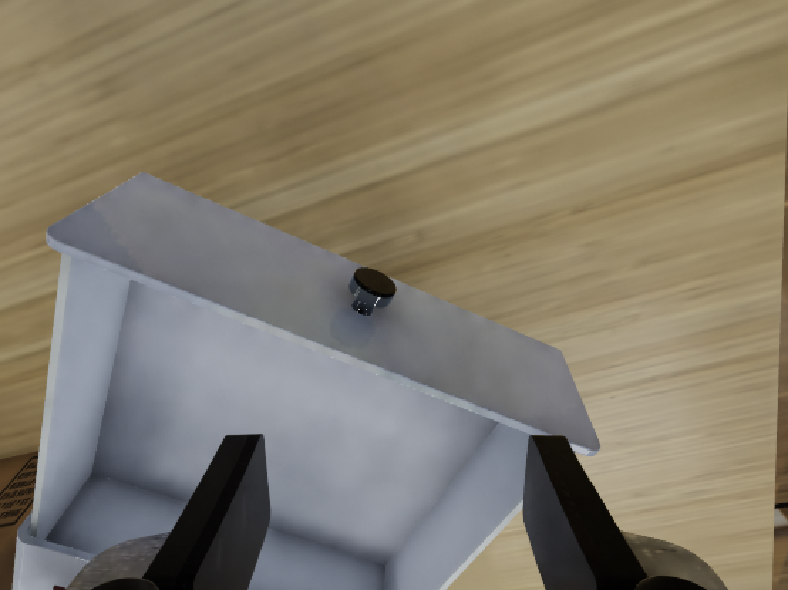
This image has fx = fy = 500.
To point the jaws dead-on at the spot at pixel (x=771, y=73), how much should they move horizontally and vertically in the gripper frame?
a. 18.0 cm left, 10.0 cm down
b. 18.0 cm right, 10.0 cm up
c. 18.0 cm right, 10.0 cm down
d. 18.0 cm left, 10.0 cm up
b
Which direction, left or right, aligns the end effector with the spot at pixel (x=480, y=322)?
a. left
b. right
b
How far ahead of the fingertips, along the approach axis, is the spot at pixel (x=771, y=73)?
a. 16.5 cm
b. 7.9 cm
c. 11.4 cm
a
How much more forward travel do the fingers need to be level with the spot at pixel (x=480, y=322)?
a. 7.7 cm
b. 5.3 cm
a
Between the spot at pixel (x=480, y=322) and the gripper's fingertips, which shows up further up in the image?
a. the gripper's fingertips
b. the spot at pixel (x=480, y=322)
b
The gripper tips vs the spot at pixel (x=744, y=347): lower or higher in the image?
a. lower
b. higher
a
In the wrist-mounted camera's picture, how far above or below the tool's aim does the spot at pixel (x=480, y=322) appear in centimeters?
0.6 cm up.
